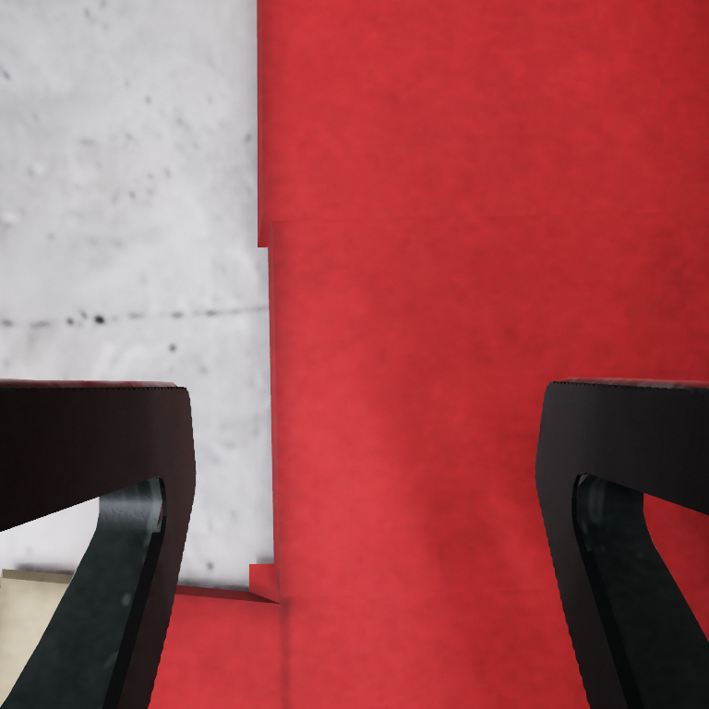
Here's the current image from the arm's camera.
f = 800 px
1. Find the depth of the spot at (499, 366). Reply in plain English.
The spot at (499, 366) has a depth from the camera of 5.8 in.
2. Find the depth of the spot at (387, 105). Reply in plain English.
The spot at (387, 105) has a depth from the camera of 6.0 in.
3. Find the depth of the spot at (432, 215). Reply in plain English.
The spot at (432, 215) has a depth from the camera of 5.9 in.
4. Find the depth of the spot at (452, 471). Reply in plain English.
The spot at (452, 471) has a depth from the camera of 5.7 in.
